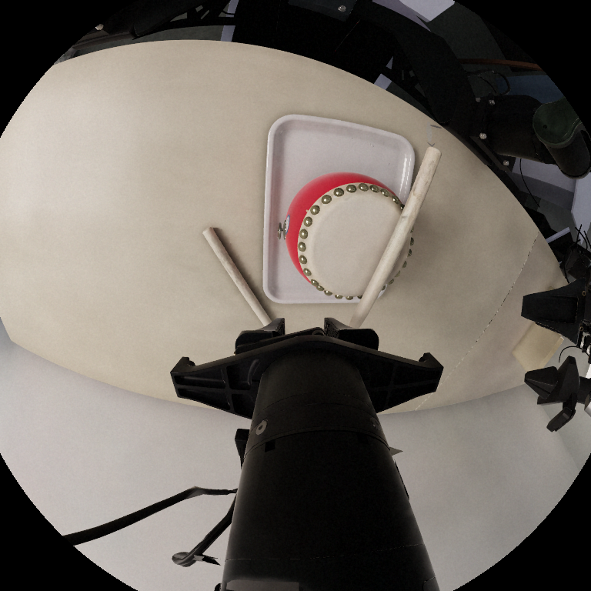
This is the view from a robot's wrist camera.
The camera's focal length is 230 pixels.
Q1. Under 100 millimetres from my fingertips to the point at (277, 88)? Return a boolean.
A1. False

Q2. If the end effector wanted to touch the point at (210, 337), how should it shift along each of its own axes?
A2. Left by 157 millimetres, down by 88 millimetres, forward by 158 millimetres

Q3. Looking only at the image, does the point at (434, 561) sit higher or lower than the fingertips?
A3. Lower

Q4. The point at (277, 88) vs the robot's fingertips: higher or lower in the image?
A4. Higher

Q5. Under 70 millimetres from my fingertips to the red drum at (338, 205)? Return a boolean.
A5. False

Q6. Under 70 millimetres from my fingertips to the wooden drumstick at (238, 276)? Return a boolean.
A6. False

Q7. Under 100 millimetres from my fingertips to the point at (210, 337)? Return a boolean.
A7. False

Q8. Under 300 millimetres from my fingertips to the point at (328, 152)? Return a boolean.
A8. True

